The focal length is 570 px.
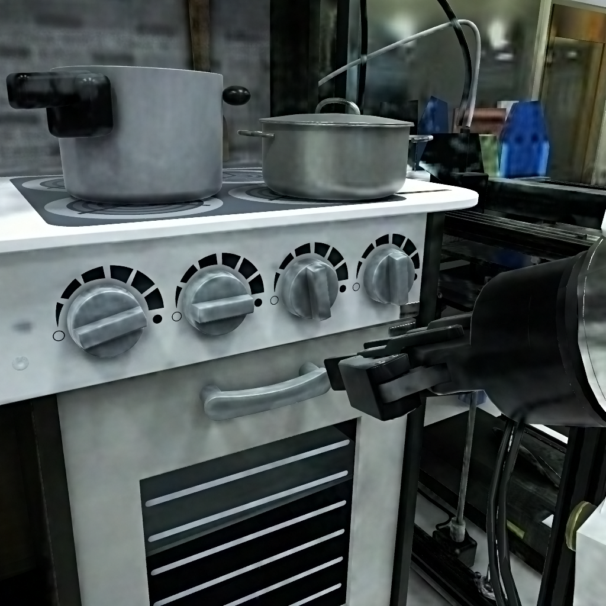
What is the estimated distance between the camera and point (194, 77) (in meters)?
0.373

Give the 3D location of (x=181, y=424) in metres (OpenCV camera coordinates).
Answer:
(-0.085, 0.085, 0.399)

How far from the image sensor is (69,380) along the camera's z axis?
1.121 ft

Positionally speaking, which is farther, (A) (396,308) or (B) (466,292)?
(B) (466,292)

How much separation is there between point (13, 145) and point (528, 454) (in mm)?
790

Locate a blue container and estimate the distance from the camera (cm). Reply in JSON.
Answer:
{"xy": [530, 140], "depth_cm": 100.6}

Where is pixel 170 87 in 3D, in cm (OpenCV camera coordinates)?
(-8.5, -13.8, 36.4)

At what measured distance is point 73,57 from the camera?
1.725 ft

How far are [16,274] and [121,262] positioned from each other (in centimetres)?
5.7

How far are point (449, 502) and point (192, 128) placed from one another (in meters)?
0.720

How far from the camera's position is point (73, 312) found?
32.2cm

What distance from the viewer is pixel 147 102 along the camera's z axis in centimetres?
36.1

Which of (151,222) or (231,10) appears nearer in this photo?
(151,222)

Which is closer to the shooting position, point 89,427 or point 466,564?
point 89,427

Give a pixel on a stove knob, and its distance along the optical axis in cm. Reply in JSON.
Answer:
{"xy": [396, 272], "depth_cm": 42.5}

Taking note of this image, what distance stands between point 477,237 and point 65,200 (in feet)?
1.266

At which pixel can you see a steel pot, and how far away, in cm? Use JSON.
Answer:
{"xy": [307, 151], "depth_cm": 40.1}

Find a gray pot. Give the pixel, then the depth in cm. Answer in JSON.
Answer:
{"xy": [148, 152], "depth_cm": 37.2}

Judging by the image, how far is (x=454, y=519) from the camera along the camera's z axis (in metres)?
0.759

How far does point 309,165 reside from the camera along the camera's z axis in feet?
1.323

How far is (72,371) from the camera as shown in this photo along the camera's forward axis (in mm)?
341
